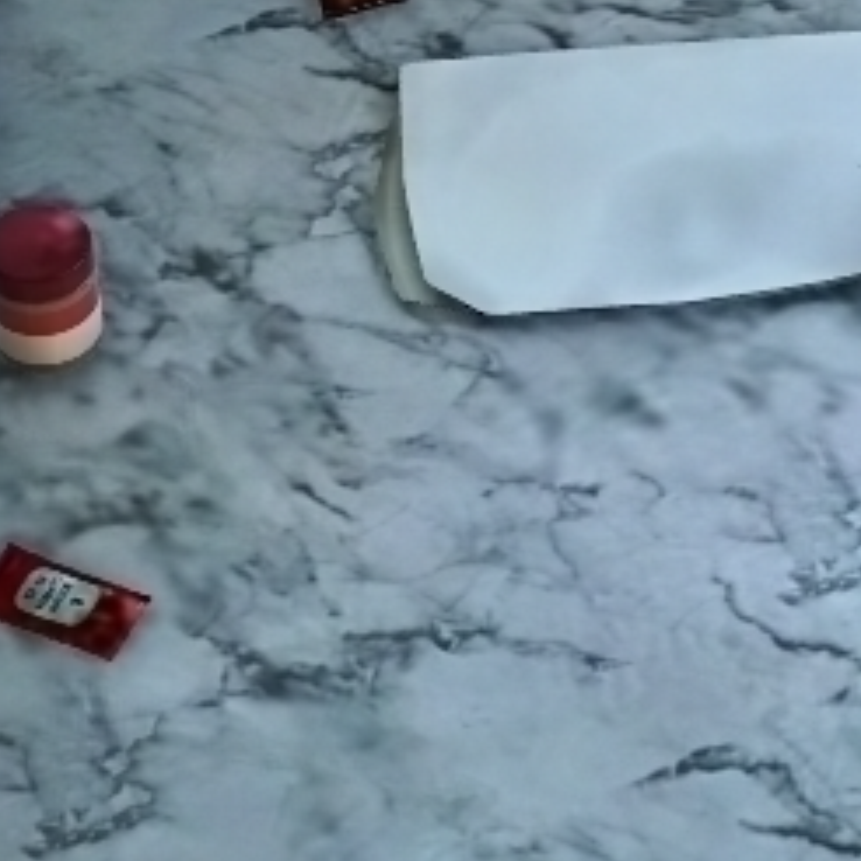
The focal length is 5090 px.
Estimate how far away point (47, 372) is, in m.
2.01
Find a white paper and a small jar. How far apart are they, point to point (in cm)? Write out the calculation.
White paper: at (712, 148), depth ~ 209.3 cm
Small jar: at (36, 292), depth ~ 198.0 cm
Offset in the image plane ~ 27.0 cm
Depth offset = 209.3 - 198.0 = 11.3 cm
Distance = sqrt(offset in the image plane**2 + depth offset**2) = sqrt(27.0**2 + 11.3**2) = 29.3 cm
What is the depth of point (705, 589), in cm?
194.0
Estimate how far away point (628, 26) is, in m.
2.16
